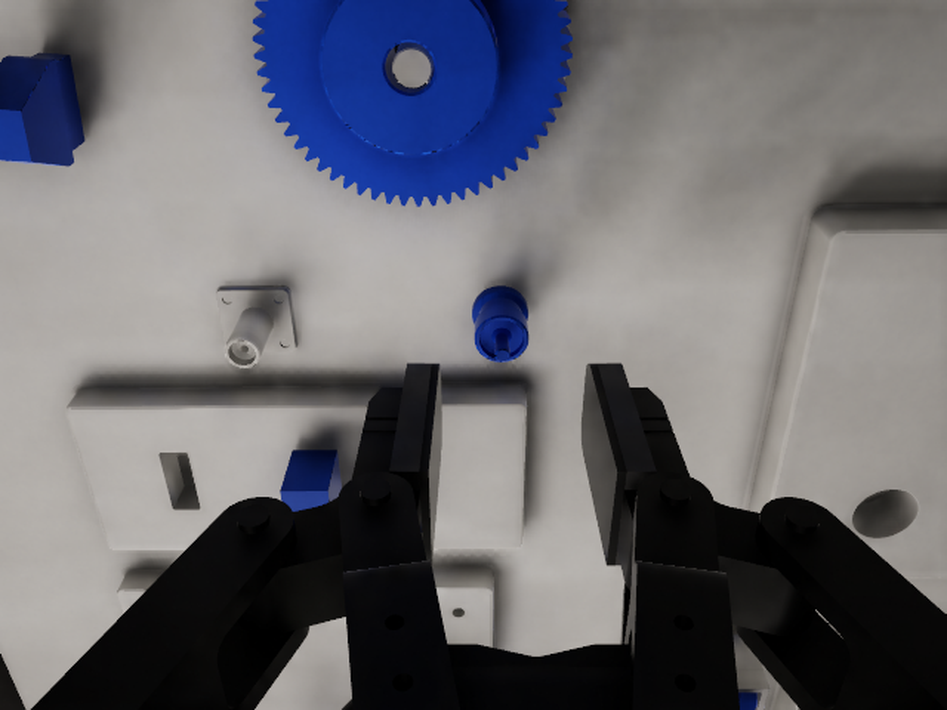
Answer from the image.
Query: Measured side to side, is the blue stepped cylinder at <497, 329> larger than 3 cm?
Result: No.
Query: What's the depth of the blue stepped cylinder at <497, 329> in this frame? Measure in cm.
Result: 19.2
